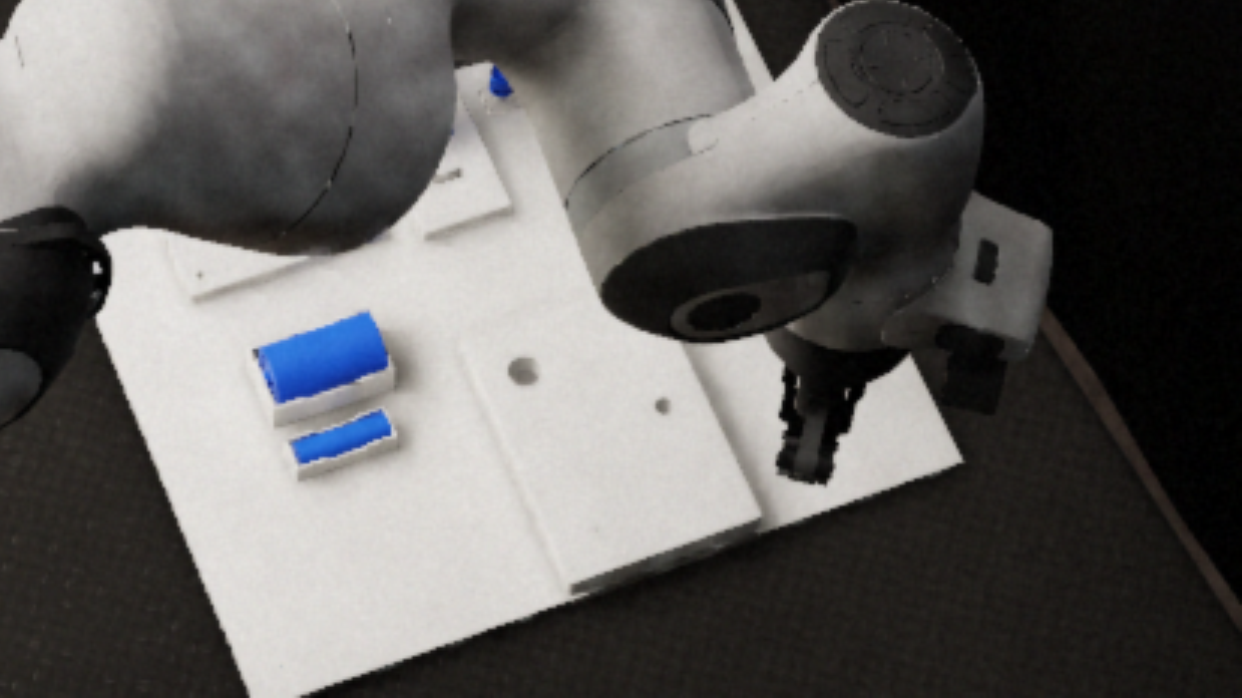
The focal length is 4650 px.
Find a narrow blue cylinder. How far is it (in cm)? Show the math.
Location: (332, 449)
Opposite edges: (294, 457), (390, 423)
Size in the image = √((390 − 294)² + (457 − 423)²) = 102 px
Real size ≈ 5.2 cm
Depth = focal length × real size ÷ size in the image = 4650 × 5.2 ÷ 102 = 237.1 cm
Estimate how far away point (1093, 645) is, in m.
2.32
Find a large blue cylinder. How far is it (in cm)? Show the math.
Location: (356, 350)
Opposite edges: (264, 379), (381, 340)
Size in the image = √((381 − 264)² + (379 − 340)²) = 123 px
Real size ≈ 6.2 cm
Depth = focal length × real size ÷ size in the image = 4650 × 6.2 ÷ 123 = 234.4 cm
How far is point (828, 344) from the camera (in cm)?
206.4
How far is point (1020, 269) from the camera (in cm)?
206.1
